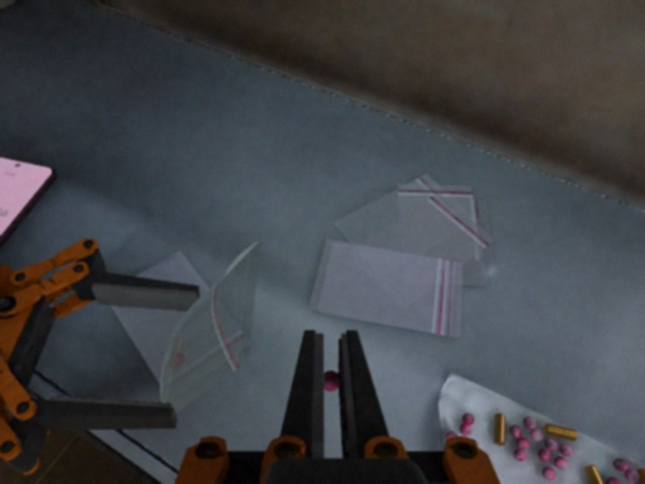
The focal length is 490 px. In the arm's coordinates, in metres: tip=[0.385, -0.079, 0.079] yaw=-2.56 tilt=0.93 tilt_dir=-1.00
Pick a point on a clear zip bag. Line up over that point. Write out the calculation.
Clear zip bag: at (227, 324)
Where the gripper would land: (326, 457)
Error right in the image ≈ -0.046 m
Error up in the image ≈ 0.027 m
Image right, in the arm's axes = (cos(yaw), sin(yaw)) = (cos(-2.56), sin(-2.56)) = (-0.836, -0.549)
Image up, in the arm's axes = (-sin(yaw), cos(yaw)) = (0.549, -0.836)
Move = error right * image right + error up * image up = -0.046 * (-0.836, -0.549) + 0.027 * (0.549, -0.836) = (0.053, 0.003) m
New position = tip + move = (0.385, -0.079) + (0.053, 0.003) = (0.438, -0.076) m
Length of the move = sqrt(0.053^2 + 0.003^2) = 0.053 m
Lined up before the move (within 0.02 m)? 0.053 >= 0.02, so no
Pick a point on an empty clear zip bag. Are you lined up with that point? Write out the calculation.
Empty clear zip bag: at (457, 282)
Where the gripper would land: (326, 457)
Error right in the image ≈ 0.106 m
Error up in the image ≈ 0.128 m
Image right, in the arm's axes = (cos(yaw), sin(yaw)) = (cos(-2.56), sin(-2.56)) = (-0.836, -0.549)
Image up, in the arm's axes = (-sin(yaw), cos(yaw)) = (0.549, -0.836)
Move = error right * image right + error up * image up = 0.106 * (-0.836, -0.549) + 0.128 * (0.549, -0.836) = (-0.018, -0.165) m
New position = tip + move = (0.385, -0.079) + (-0.018, -0.165) = (0.367, -0.244) m
Length of the move = sqrt((-0.018)^2 + (-0.165)^2) = 0.166 m
Lined up (within 0.02 m)? 0.166 >= 0.02, so no
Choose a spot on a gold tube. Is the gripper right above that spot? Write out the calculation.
Gold tube: at (567, 434)
Where the gripper would land: (326, 457)
Error right in the image ≈ 0.156 m
Error up in the image ≈ 0.011 m
Image right, in the arm's axes = (cos(yaw), sin(yaw)) = (cos(-2.56), sin(-2.56)) = (-0.836, -0.549)
Image up, in the arm's axes = (-sin(yaw), cos(yaw)) = (0.549, -0.836)
Move = error right * image right + error up * image up = 0.156 * (-0.836, -0.549) + 0.011 * (0.549, -0.836) = (-0.124, -0.095) m
New position = tip + move = (0.385, -0.079) + (-0.124, -0.095) = (0.261, -0.174) m
Length of the move = sqrt((-0.124)^2 + (-0.095)^2) = 0.156 m
Lined up (within 0.02 m)? 0.156 >= 0.02, so no
